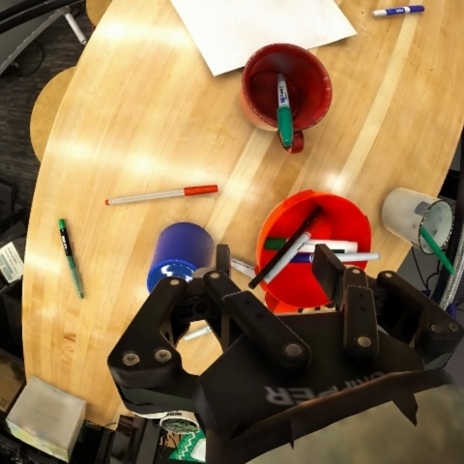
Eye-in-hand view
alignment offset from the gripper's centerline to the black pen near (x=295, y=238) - 2.1 inches right, 1.3 inches down
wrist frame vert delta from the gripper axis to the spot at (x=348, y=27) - 9.5 inches up
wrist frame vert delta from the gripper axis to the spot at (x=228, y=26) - 8.8 inches up
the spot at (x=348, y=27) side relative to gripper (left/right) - right
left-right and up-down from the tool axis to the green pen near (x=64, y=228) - 10.1 inches left, 1.5 inches down
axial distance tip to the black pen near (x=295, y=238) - 4.3 inches
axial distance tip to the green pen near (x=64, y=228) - 5.8 inches
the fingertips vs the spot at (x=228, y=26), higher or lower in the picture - lower
